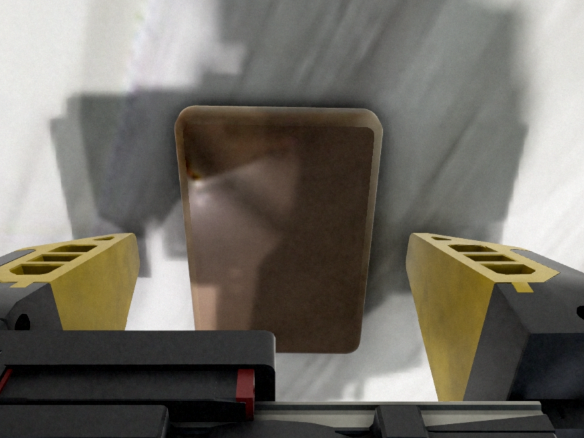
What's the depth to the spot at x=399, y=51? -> Maybe 6.0 inches.
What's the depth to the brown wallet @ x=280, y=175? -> Maybe 6.2 inches.
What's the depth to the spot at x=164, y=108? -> Maybe 6.2 inches.
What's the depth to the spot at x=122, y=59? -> Maybe 5.9 inches.
